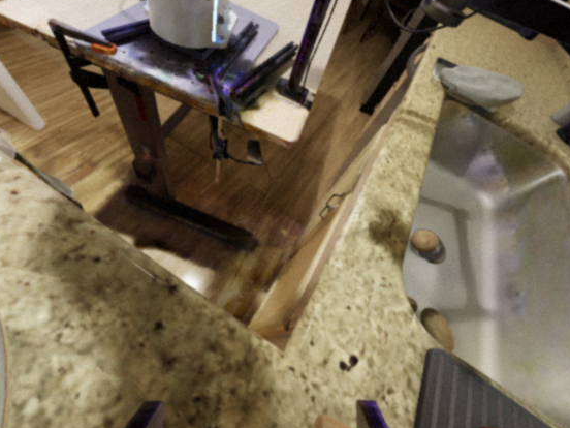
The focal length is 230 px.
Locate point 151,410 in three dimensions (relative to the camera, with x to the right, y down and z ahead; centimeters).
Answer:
(-5.1, 7.5, 9.0)

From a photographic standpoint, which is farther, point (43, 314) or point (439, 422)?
point (439, 422)

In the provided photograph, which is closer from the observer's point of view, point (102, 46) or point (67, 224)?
point (67, 224)

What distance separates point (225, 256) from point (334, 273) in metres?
0.967

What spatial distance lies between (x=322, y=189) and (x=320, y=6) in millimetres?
1215

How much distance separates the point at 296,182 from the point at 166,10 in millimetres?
1187

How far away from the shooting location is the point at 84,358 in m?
0.200

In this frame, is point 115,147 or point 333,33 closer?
point 333,33

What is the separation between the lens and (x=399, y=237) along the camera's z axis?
369 millimetres

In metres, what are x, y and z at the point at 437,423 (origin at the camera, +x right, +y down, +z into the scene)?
(0.154, 0.212, 0.250)

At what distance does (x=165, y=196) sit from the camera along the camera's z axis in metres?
1.084

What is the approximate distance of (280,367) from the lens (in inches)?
9.50

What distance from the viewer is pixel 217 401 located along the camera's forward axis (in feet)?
0.702

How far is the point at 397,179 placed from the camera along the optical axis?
17.09 inches

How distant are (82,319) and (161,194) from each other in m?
0.972

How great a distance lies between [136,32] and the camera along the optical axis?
1.599ft

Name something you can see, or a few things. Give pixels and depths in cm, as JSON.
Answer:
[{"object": "drying mat", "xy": [445, 418], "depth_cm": 25.5}, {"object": "white panel", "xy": [18, 104], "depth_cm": 107.4}]

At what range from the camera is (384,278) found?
32.7cm
